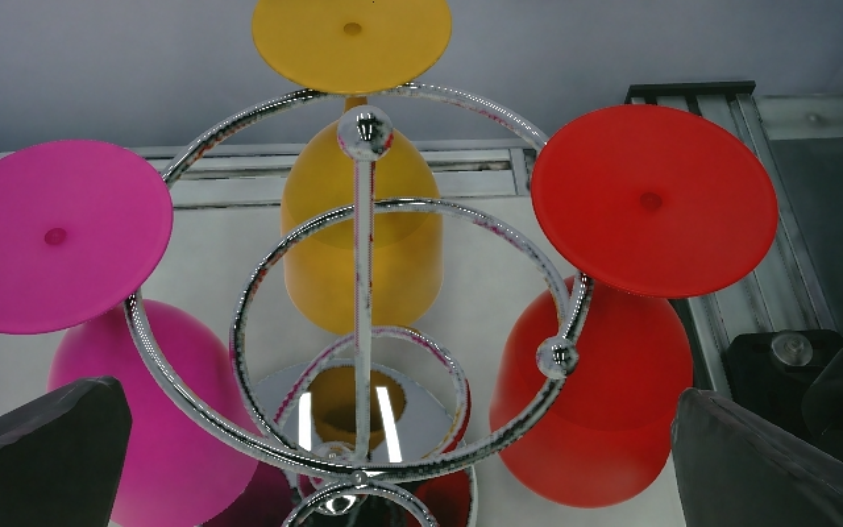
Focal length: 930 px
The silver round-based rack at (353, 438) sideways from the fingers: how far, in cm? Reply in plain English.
That's 3.3 cm left.
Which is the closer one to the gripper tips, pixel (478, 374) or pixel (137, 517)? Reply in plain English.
Pixel (137, 517) is closer.
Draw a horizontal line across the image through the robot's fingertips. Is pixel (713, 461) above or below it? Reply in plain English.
In the image, pixel (713, 461) is below the robot's fingertips.
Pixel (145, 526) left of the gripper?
Yes
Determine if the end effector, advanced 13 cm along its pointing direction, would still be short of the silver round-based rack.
Yes
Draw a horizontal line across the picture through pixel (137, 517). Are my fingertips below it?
No.
